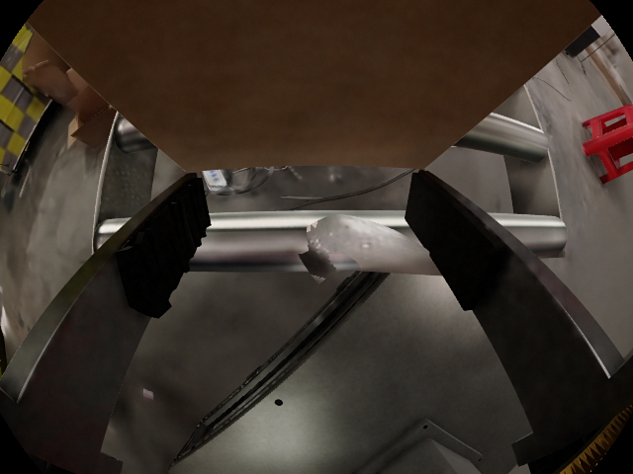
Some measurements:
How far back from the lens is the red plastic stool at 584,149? 78.5 cm
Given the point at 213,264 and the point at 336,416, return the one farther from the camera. the point at 336,416
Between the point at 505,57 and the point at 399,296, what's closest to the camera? the point at 505,57
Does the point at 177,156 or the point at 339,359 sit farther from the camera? the point at 339,359
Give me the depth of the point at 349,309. 27.6 cm
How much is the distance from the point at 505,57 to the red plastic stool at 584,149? 177.4 cm
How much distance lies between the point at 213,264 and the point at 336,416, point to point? 24.7 cm
